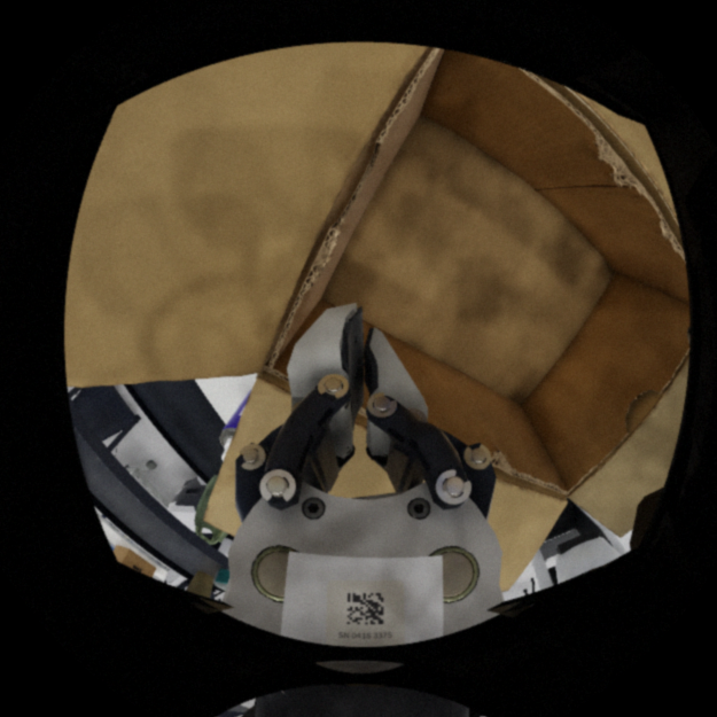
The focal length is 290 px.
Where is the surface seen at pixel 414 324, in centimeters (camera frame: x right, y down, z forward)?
(6.1, -3.7, 30.3)

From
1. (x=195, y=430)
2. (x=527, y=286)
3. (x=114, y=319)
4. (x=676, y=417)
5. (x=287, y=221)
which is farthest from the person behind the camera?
(x=195, y=430)

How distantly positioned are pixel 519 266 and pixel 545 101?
192mm

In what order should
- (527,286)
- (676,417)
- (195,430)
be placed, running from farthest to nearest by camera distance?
1. (195,430)
2. (527,286)
3. (676,417)

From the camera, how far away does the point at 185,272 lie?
94mm

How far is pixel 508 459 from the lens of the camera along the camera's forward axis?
0.208 m

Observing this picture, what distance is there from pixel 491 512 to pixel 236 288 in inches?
9.25

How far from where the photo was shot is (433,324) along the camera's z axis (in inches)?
11.85

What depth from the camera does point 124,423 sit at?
1336 mm

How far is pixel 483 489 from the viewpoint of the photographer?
72 mm

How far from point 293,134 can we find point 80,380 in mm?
138

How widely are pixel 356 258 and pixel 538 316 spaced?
217 millimetres

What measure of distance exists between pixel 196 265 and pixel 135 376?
62mm

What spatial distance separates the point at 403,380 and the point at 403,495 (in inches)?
1.79

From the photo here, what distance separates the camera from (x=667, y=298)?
0.160 metres

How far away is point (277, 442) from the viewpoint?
0.230ft

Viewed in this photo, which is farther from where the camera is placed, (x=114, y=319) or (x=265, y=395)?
(x=265, y=395)

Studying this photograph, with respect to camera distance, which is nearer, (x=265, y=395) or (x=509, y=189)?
(x=265, y=395)

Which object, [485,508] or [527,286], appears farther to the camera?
[527,286]

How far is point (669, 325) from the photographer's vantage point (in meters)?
0.154

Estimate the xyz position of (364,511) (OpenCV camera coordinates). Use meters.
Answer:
(0.001, 0.037, 0.063)

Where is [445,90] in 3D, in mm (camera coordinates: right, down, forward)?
(63, -194, 135)

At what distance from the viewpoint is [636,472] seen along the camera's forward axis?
6.64 inches
